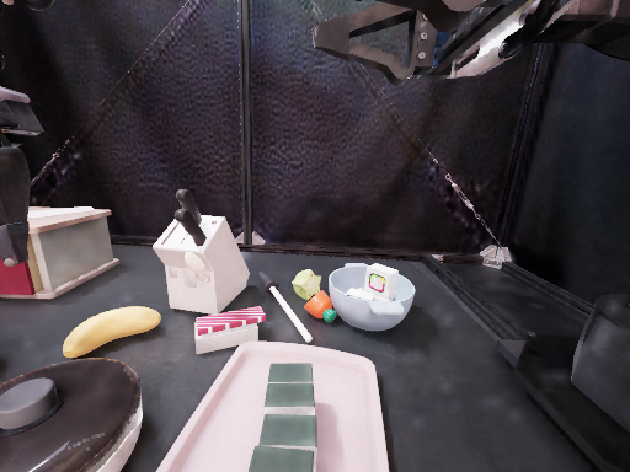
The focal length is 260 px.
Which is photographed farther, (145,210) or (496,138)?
(145,210)

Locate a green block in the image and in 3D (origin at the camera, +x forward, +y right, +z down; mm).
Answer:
[278,371], at (221, -30, 114)

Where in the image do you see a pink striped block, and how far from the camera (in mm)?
(243, 330), 308 mm

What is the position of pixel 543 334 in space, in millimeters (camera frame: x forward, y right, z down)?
(311, 269, 117)

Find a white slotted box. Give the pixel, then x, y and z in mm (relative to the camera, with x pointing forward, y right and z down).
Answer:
[222, 278], at (366, -129, 59)

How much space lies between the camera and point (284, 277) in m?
0.51

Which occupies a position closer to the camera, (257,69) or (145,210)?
(257,69)

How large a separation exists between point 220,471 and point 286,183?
52.2cm

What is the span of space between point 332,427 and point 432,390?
0.11 metres

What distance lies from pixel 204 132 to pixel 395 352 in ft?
1.90

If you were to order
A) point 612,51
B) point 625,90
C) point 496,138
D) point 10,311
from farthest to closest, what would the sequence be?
point 496,138
point 625,90
point 10,311
point 612,51

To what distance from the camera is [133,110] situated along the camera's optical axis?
587mm

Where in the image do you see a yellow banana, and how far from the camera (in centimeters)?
[89,333], 27.8 centimeters

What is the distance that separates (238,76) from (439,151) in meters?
0.47

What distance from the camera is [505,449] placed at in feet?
0.68

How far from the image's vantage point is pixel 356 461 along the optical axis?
0.629 feet

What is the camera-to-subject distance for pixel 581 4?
0.453ft

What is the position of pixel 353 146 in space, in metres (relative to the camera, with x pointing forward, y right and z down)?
(0.594, 0.087, -0.201)

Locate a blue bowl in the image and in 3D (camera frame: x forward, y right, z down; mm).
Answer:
(385,318), at (327, 88, 103)

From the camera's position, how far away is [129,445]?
0.571 ft

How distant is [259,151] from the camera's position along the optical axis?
0.60 meters

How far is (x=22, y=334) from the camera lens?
1.018ft
